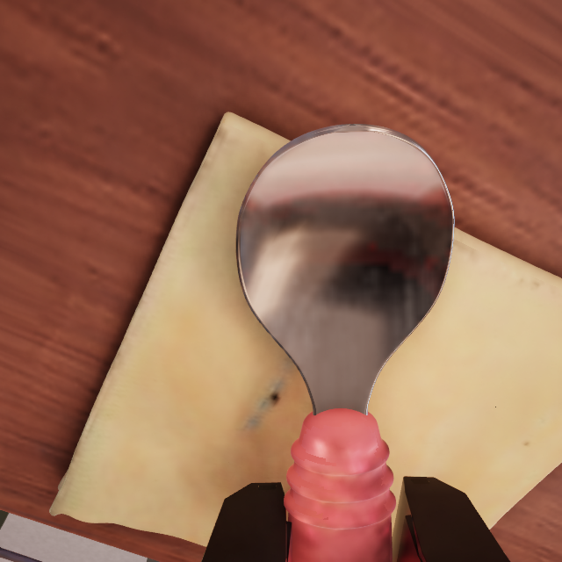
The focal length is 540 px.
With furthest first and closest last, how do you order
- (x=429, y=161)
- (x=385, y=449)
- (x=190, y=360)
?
1. (x=190, y=360)
2. (x=385, y=449)
3. (x=429, y=161)

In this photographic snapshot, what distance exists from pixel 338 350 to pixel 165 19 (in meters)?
0.063

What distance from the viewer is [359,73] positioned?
96 mm

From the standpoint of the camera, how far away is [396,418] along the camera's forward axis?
0.120 m

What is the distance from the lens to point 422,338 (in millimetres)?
110

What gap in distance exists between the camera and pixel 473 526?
9.0 cm

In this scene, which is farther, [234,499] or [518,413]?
[518,413]

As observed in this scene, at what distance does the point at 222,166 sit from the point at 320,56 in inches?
1.01

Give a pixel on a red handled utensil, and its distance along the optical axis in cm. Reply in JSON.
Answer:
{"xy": [372, 201], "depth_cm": 7.7}

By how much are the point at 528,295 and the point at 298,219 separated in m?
0.055

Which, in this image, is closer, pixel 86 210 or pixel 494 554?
pixel 494 554

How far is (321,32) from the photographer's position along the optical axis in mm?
93

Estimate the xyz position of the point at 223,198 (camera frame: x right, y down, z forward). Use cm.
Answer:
(-1.0, -1.5, 9.7)

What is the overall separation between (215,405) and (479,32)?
8.8 cm

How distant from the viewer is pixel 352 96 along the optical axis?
0.098m

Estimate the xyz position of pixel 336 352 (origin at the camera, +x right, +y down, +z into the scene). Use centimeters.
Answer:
(0.9, 1.2, 9.0)

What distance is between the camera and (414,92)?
9.7cm

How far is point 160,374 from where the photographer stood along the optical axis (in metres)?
0.114
